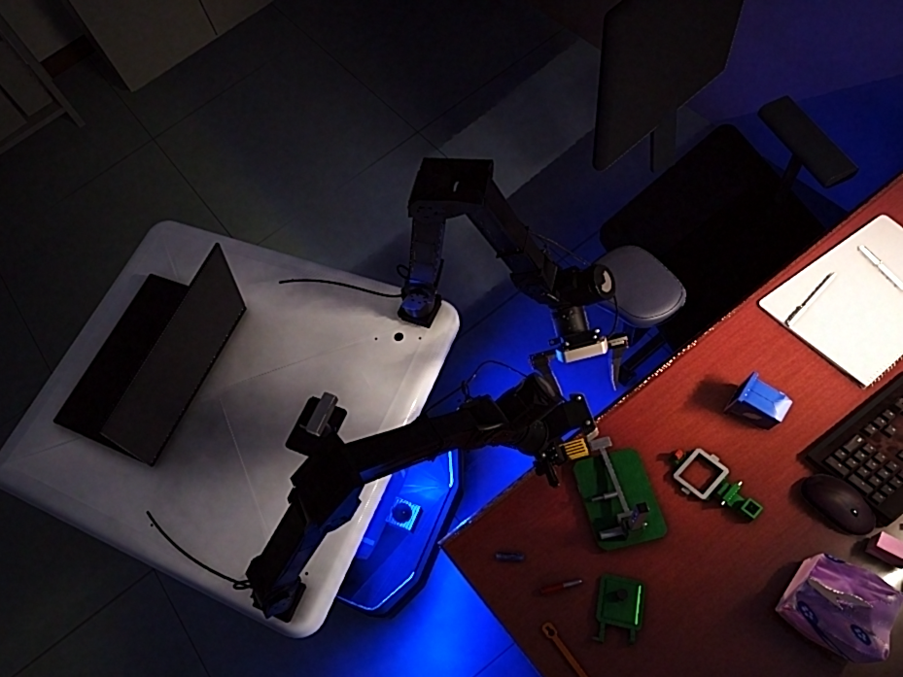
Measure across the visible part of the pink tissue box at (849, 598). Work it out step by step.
Physical size: about 12.4 cm
Endpoints: (823, 646), (866, 569)
Size in pixels = sqrt((866 - 823)^2 + (646 - 569)^2) = 88 px
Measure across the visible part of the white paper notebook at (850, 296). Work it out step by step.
Physical size: about 22.6 cm
Endpoints: (822, 256), (896, 361)
Size in pixels = sqrt((896 - 822)^2 + (361 - 256)^2) = 128 px
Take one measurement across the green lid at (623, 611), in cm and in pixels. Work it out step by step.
Physical size: about 6.7 cm
Endpoints: (597, 607), (642, 615)
Size in pixels = sqrt((642 - 597)^2 + (615 - 607)^2) = 46 px
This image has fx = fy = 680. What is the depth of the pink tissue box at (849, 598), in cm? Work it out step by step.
Distance = focal length * physical size / size in pixels = 680 * 12.4 / 88 = 95.8 cm
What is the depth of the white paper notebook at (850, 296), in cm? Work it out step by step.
Distance = focal length * physical size / size in pixels = 680 * 22.6 / 128 = 120.1 cm
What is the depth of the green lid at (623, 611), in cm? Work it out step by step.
Distance = focal length * physical size / size in pixels = 680 * 6.7 / 46 = 99.0 cm
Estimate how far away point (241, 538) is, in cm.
123.6
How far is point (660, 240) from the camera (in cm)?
165.6
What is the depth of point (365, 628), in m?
1.85
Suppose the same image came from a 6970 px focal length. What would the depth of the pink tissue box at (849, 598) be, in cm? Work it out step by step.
Distance = focal length * physical size / size in pixels = 6970 * 12.4 / 88 = 982.1 cm
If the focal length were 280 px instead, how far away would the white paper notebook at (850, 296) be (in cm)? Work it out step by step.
Distance = focal length * physical size / size in pixels = 280 * 22.6 / 128 = 49.4 cm
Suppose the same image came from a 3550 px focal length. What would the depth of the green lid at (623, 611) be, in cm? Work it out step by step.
Distance = focal length * physical size / size in pixels = 3550 * 6.7 / 46 = 517.1 cm
